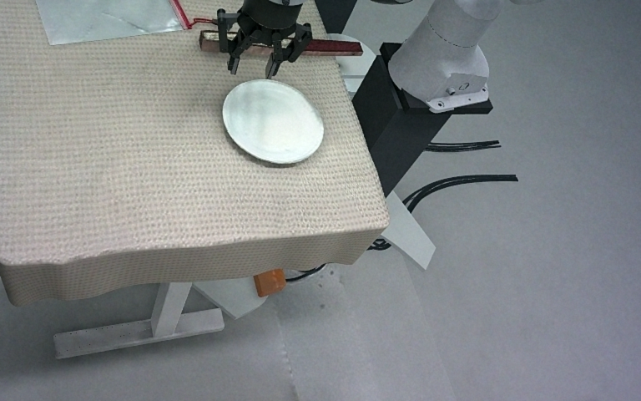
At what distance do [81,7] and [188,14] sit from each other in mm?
186

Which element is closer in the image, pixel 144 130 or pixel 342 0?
pixel 144 130

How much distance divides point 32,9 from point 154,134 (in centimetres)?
31.1

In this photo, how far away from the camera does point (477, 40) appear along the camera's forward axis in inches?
43.18

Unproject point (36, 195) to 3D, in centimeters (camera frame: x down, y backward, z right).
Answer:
(-0.8, -85.0, -40.0)

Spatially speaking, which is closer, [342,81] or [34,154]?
[34,154]

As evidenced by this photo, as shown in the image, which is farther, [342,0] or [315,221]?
[342,0]

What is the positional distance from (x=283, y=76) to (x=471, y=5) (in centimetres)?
35.6

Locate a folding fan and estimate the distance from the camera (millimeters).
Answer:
[352,47], 1215 millimeters

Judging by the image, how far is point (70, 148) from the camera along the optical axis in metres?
0.91

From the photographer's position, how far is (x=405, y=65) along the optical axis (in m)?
1.17

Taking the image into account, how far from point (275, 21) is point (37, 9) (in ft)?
1.60

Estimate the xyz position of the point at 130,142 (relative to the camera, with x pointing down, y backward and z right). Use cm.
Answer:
(-9.1, -94.5, -29.7)

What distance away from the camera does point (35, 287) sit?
0.88m

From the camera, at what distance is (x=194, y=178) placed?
949 millimetres

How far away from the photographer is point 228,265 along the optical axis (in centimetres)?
99.3

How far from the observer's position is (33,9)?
101.8cm

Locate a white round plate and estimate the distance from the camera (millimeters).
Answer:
(253, 109), 1053 millimeters

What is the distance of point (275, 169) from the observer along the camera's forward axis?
3.312 feet
